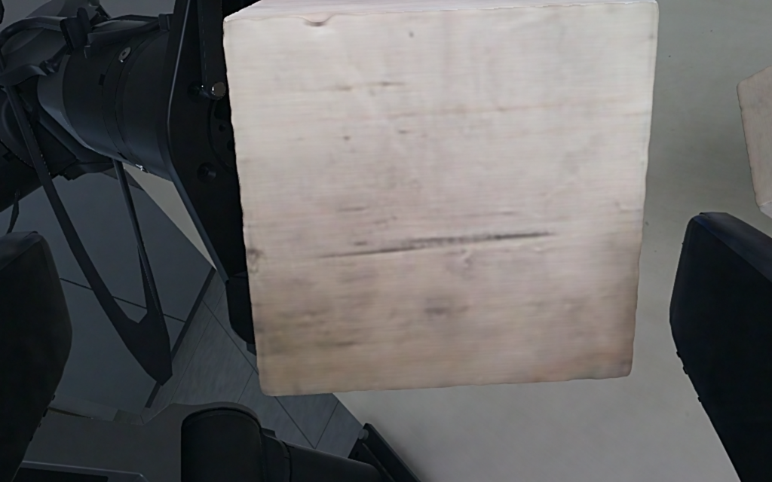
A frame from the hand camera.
the point at [136, 117] camera range: 25.7 cm.
the point at [381, 178] camera range: 15.1 cm.
the point at [468, 195] camera range: 15.3 cm.
lateral correction for the point at [136, 117]: Left.
